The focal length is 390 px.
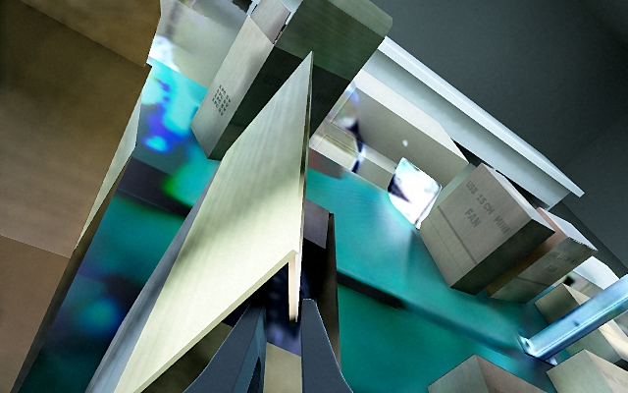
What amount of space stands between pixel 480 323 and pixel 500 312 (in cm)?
14.1

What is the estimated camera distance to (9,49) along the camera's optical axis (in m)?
0.102

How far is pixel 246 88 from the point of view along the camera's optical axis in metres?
0.630

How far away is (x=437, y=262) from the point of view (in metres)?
0.937

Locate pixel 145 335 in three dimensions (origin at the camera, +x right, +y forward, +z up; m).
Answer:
(-0.061, 0.144, -0.051)

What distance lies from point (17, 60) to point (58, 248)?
0.077 metres

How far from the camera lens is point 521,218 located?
80.2cm

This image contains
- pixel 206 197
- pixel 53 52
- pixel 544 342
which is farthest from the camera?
pixel 544 342

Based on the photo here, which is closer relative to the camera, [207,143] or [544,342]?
[207,143]

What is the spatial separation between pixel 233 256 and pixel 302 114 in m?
0.068

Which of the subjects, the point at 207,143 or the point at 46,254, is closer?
the point at 46,254

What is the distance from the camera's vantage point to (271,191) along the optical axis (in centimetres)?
12.5

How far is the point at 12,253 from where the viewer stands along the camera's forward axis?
15.3 centimetres

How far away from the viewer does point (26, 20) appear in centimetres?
9.7

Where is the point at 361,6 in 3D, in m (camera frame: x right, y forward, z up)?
(0.074, 0.616, 0.297)

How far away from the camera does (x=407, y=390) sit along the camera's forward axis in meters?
0.563

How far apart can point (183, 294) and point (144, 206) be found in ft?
1.410
